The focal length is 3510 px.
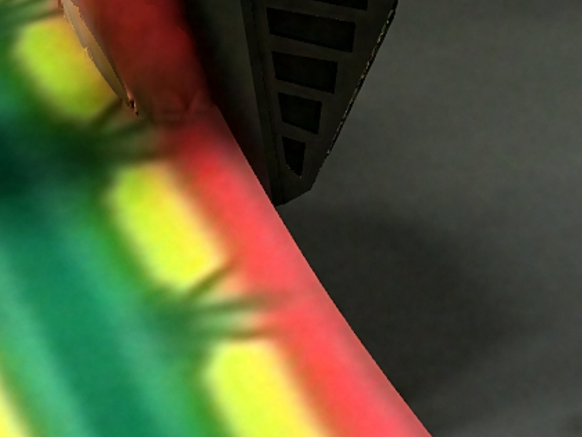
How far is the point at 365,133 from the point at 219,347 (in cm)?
11.8

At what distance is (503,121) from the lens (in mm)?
449

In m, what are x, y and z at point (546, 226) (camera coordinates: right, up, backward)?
(0.031, -0.001, -0.427)

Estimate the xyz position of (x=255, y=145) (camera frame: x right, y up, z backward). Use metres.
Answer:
(-0.004, 0.008, -0.364)

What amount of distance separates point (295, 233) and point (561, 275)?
0.036m

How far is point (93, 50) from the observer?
0.374 meters

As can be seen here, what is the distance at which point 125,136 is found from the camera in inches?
14.43

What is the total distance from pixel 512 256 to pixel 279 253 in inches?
3.13

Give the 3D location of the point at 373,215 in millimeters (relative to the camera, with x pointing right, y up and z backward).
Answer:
(10, 0, -435)

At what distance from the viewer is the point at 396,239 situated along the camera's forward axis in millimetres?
429

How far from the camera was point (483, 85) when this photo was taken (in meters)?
0.458

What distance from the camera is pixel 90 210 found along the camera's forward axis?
0.358 m

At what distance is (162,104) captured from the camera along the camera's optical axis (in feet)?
1.200

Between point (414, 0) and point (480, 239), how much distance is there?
63 mm

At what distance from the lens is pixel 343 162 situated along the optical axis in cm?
44.7

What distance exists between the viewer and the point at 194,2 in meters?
0.369

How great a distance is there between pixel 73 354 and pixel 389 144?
4.61 inches
